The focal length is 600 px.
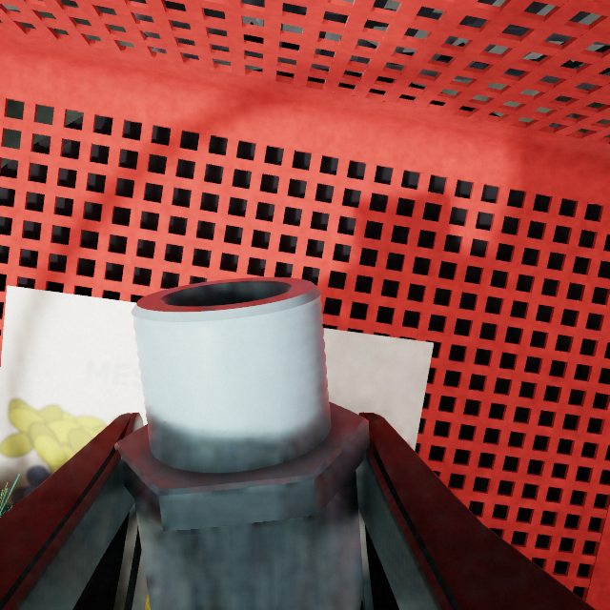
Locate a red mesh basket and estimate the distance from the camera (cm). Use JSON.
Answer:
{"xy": [73, 359], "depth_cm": 17.4}

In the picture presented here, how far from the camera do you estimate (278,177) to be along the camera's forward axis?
179 millimetres

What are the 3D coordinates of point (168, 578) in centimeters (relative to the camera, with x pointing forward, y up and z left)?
(7.5, -3.4, 1.7)

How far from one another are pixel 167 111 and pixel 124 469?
4.57 inches

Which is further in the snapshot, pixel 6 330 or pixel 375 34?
pixel 6 330

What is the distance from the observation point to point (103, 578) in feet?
0.278

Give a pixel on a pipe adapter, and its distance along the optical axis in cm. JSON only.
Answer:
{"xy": [253, 501], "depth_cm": 6.9}

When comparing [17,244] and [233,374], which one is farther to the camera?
[17,244]

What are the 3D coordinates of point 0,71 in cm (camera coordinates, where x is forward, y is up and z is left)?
(16.2, 6.3, 8.3)

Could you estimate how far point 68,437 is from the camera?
17.7cm

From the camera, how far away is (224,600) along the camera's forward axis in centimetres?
7.2

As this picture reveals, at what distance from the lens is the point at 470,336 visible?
0.181 metres

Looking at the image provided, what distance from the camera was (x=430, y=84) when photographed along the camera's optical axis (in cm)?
13.9

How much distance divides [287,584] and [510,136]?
137 millimetres

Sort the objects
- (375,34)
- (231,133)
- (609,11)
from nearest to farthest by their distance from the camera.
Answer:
1. (609,11)
2. (375,34)
3. (231,133)

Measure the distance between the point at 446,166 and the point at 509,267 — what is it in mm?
36

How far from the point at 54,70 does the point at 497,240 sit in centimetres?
13.3

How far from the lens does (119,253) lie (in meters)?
0.179

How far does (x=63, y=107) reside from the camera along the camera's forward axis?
164 mm
